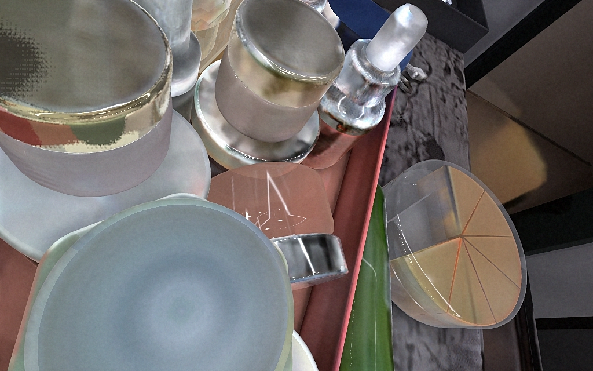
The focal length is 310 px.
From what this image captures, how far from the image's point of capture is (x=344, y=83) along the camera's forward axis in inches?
4.83

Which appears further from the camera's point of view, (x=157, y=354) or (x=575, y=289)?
(x=575, y=289)

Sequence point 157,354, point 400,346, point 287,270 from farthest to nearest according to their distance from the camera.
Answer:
1. point 400,346
2. point 287,270
3. point 157,354

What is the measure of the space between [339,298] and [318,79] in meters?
0.076

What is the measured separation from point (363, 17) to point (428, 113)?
11.7cm

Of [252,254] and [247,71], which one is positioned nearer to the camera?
[252,254]

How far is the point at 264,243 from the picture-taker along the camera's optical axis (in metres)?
0.050

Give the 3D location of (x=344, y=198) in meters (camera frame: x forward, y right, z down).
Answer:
(0.155, 0.024, 0.007)

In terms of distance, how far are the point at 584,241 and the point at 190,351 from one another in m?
1.349

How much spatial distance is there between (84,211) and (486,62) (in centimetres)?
69.2

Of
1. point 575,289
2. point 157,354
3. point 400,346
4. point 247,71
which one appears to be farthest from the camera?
point 575,289

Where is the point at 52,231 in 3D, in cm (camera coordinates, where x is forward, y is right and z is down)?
(7.0, -5.5, 1.0)

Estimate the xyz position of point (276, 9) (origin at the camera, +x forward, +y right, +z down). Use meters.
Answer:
(0.090, -0.006, -0.051)

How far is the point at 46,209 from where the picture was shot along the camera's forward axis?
7.1cm

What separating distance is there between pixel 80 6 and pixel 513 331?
0.568 m

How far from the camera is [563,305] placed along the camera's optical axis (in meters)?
1.027

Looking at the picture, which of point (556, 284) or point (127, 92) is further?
point (556, 284)

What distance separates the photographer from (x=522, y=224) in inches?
46.83

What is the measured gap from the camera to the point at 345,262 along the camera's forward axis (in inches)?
3.98

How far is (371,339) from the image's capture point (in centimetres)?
12.1

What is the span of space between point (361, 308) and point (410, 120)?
0.490ft

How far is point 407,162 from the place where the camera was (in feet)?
0.667

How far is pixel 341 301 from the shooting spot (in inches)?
4.29
